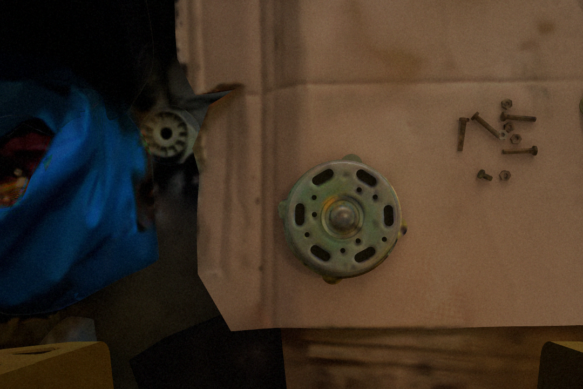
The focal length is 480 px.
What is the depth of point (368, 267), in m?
0.31
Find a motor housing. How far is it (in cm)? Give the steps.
Pixel: (321, 220)
Edges: (315, 165), (368, 272)
Size in pixels = √((368 − 315)² + (272 − 165)²) = 119 px
True size ≈ 7.7 cm
Depth = focal length × true size ÷ size in pixels = 480 × 7.7 ÷ 119 = 31.1 cm
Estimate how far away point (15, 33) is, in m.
0.62
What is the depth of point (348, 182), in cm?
31.2
